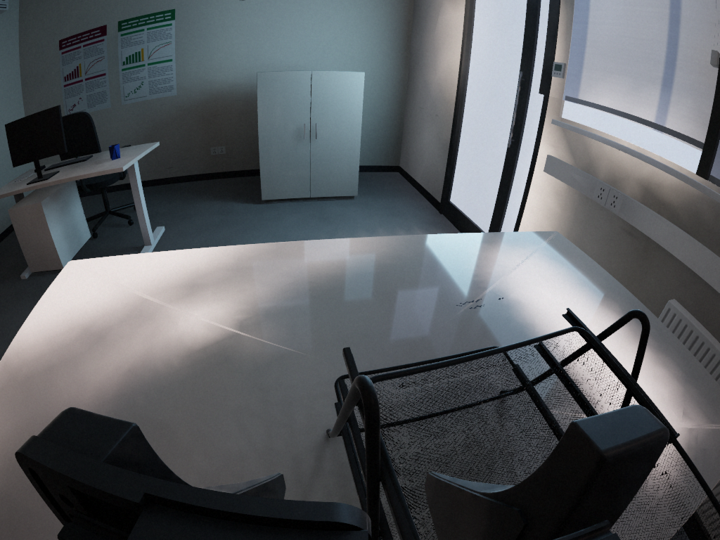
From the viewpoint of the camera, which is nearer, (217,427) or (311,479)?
(311,479)

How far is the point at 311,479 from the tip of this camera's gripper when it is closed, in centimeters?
30.6

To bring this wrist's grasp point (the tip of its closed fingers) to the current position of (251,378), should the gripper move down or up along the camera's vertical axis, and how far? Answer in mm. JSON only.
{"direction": "down", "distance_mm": 79}

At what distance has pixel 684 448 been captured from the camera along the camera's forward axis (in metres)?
0.35

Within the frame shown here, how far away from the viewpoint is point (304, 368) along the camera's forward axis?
54.3cm

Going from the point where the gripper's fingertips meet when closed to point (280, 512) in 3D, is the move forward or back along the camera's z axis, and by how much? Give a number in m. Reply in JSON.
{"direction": "back", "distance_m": 0.104}

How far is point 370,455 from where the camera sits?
187 millimetres

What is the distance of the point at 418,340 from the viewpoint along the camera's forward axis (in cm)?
61.3

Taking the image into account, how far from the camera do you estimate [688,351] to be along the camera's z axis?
1.847 feet

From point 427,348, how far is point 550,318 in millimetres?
324

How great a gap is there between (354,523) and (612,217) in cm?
168.6

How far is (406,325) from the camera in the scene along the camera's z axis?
64.7 cm

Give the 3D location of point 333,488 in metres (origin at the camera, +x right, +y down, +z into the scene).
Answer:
(-0.034, 0.281, 0.371)

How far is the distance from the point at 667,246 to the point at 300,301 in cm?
135.1

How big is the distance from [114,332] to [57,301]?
0.27 m

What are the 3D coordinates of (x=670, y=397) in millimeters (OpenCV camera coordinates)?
(652, 268, 459)

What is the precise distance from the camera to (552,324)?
0.66 metres

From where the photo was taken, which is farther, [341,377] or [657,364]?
[657,364]

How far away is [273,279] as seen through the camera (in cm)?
74.9

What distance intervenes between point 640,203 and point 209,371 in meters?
1.59

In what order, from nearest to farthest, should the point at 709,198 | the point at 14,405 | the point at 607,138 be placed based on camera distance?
the point at 14,405 → the point at 709,198 → the point at 607,138

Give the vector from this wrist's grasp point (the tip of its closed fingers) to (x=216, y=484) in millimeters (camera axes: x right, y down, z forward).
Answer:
(-186, 183, 217)

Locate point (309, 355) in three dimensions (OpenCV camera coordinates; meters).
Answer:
(-0.088, 0.148, 0.568)

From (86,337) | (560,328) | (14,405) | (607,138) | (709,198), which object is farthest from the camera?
(607,138)

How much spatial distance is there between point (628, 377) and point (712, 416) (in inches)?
21.68

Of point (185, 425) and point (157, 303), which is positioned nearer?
point (185, 425)

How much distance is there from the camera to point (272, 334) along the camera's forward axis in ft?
1.98
